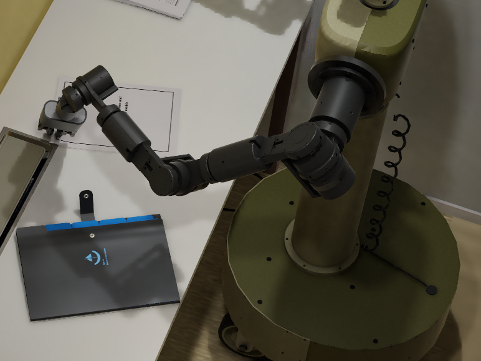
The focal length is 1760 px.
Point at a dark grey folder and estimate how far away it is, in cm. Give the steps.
Pixel: (126, 263)
Opposite edges: (20, 260), (167, 242)
Size in the image = sqrt((167 - 20)**2 + (260 - 242)**2) = 148 px
Real size ~ 33.3 cm
Distance = focal length * real size / size in the image = 1760 * 33.3 / 148 = 396.0 cm
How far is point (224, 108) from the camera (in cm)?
421.7
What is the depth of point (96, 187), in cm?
405.2
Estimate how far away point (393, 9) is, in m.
3.677
